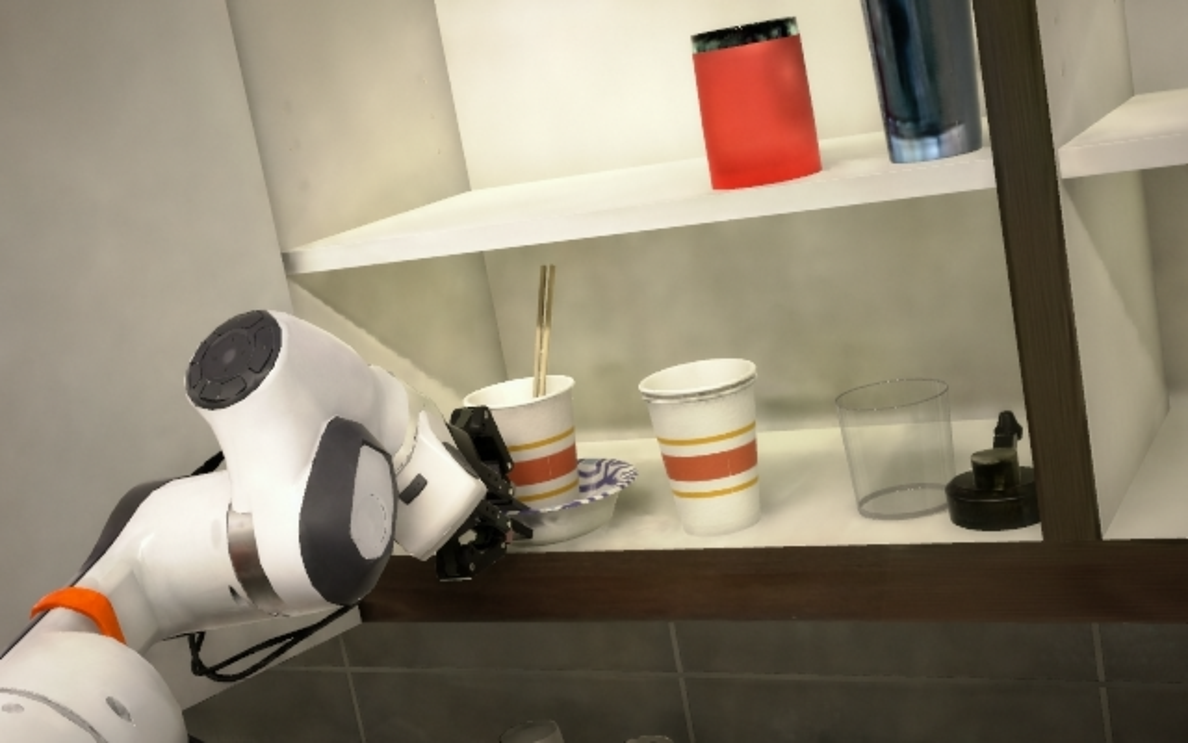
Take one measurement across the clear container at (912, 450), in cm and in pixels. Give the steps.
Real size ≈ 7.4 cm
Edge pixels: (846, 454), (951, 445)
Apparent size = √((951 - 846)² + (454 - 445)²) = 105 px
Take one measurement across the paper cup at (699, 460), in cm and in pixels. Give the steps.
Real size ≈ 6.9 cm
Edge pixels: (664, 466), (757, 451)
Apparent size = √((757 - 664)² + (466 - 451)²) = 94 px
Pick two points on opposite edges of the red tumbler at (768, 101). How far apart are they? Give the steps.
Real size ≈ 7.7 cm
Edge pixels: (700, 113), (810, 95)
Apparent size = √((810 - 700)² + (113 - 95)²) = 111 px
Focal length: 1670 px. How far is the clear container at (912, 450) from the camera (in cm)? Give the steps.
Depth = focal length × real size / apparent size = 1670 × 7.4 / 105 = 117.7 cm
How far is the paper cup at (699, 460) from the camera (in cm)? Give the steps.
Depth = focal length × real size / apparent size = 1670 × 6.9 / 94 = 122.6 cm
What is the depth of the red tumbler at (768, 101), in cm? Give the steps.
Depth = focal length × real size / apparent size = 1670 × 7.7 / 111 = 115.8 cm
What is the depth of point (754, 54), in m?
1.124
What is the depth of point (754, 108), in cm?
113.0
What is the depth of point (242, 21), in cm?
129.4
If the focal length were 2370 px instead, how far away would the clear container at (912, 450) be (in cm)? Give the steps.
Depth = focal length × real size / apparent size = 2370 × 7.4 / 105 = 167.0 cm
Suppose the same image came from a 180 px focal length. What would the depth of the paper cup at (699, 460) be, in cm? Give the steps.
Depth = focal length × real size / apparent size = 180 × 6.9 / 94 = 13.2 cm
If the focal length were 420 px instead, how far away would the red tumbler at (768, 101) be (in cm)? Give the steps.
Depth = focal length × real size / apparent size = 420 × 7.7 / 111 = 29.1 cm
